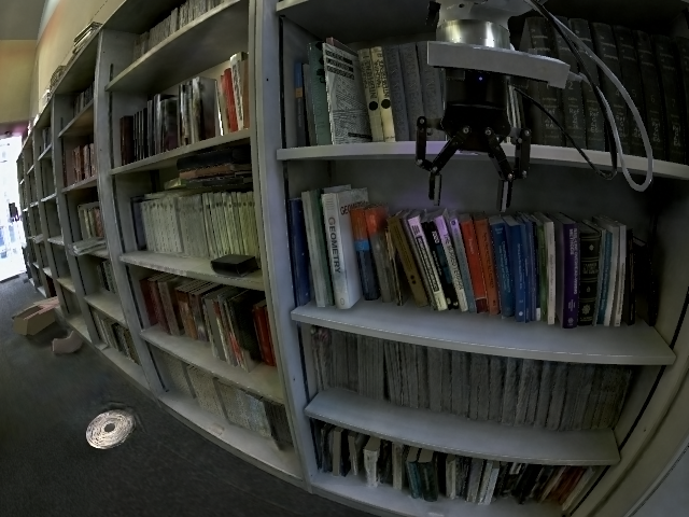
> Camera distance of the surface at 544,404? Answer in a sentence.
The camera is separated from the surface at 544,404 by 656 millimetres.
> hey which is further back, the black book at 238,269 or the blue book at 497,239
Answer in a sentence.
Of the black book at 238,269 and the blue book at 497,239, the camera is farther from the black book.
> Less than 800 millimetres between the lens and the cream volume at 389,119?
yes
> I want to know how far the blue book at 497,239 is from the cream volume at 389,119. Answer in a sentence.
The blue book at 497,239 and the cream volume at 389,119 are 368 millimetres apart.
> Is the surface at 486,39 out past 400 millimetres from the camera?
no
